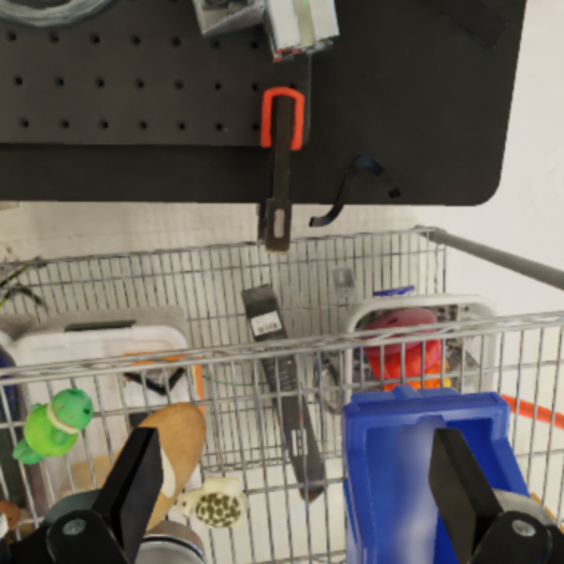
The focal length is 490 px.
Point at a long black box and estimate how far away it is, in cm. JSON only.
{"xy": [255, 302], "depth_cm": 91.7}
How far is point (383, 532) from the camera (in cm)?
50.3
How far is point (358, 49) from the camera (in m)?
0.342
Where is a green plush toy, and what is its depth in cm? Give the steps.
Position in the image: (43, 426)
Edge pixels: (27, 463), (78, 388)
Apparent span = sqrt((78 - 27)^2 + (463 - 388)^2) = 91 px
Real span ≈ 7.7 cm
Depth = focal length * real span / apparent span = 490 * 7.7 / 91 = 41.5 cm
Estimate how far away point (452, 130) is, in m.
0.367
